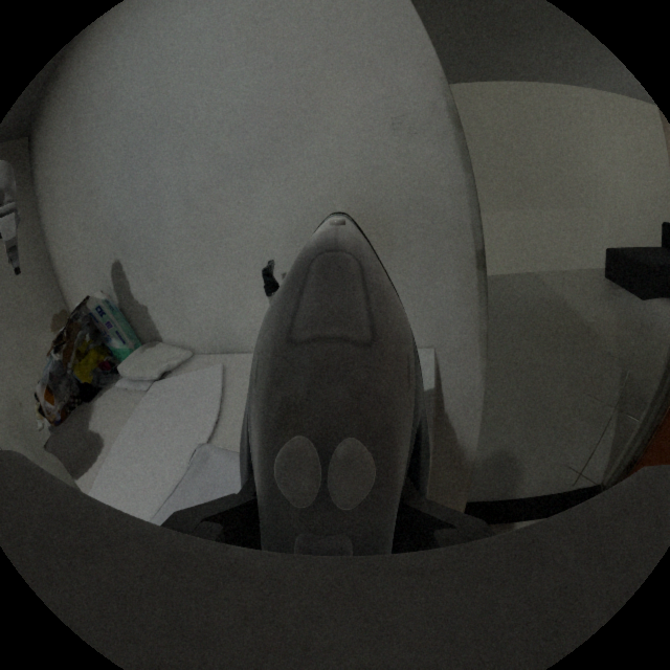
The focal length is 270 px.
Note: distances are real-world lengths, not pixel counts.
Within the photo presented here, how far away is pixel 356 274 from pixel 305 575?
2.90 inches

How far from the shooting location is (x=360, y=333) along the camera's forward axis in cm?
6.2

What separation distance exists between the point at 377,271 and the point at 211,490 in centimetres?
36.1

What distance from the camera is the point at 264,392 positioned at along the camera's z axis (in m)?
0.061

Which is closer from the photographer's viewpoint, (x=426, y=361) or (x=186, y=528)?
(x=186, y=528)

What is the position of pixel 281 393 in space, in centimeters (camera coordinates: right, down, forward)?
(-1.1, 1.2, 5.5)

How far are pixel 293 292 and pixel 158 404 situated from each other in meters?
0.691

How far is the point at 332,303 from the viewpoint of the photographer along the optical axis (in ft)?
0.219

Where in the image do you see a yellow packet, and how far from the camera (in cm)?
(85,360), 73.8 cm

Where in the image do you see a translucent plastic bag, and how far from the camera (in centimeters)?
(67, 387), 66.4 centimeters

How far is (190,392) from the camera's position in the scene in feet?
1.973

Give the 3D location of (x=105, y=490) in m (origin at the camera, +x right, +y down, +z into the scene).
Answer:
(-0.444, 0.301, 0.332)

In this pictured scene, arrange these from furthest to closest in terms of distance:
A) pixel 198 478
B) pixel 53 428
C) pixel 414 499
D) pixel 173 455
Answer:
pixel 53 428, pixel 173 455, pixel 198 478, pixel 414 499

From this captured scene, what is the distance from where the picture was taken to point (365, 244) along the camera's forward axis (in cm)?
10.1

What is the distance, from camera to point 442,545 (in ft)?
0.134

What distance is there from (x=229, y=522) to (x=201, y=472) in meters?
0.372

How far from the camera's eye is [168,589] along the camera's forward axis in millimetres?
20

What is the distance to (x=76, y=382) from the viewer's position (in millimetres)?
692

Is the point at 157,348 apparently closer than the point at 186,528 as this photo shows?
No
